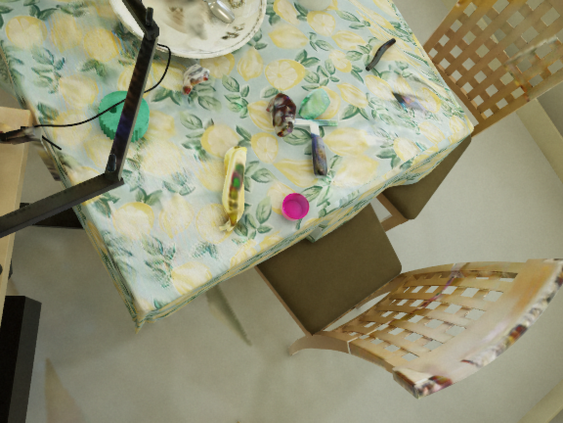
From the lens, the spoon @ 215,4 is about 105.9cm away.
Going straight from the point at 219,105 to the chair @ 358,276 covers 61.8cm.
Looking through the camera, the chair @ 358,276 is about 132.2cm away.
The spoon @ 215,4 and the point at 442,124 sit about 61.2cm from each other.
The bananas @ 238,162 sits 95.1cm from the camera.
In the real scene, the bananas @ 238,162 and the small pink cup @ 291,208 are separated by 15.2cm, point to point.
